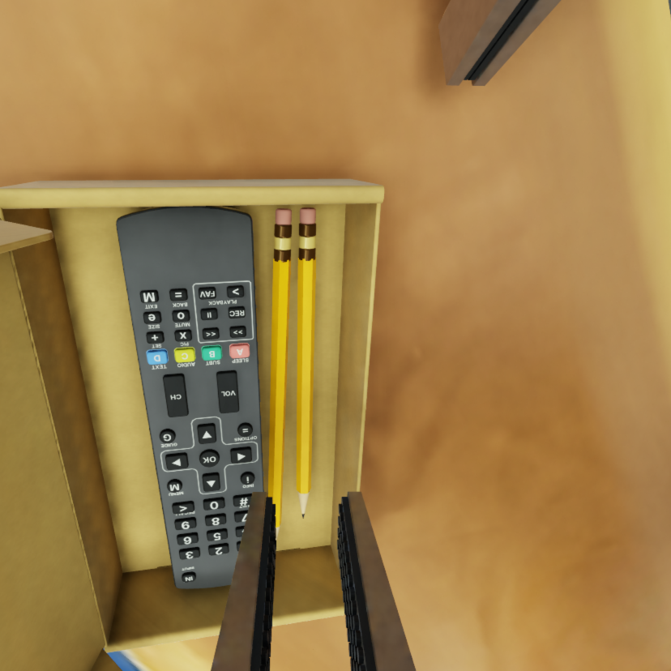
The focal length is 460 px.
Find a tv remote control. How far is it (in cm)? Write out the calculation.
Location: (217, 455)
Edges: (145, 403), (260, 384)
Apparent span = √((260 − 145)² + (403 − 384)²) = 117 px
True span ≈ 4.8 cm
Distance from the camera = focal length × true span / apparent span = 460 × 4.8 / 117 = 18.9 cm
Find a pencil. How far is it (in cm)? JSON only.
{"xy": [309, 214], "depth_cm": 18.3}
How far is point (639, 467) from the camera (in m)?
0.288
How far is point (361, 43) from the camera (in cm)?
17.1
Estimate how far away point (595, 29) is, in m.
0.183
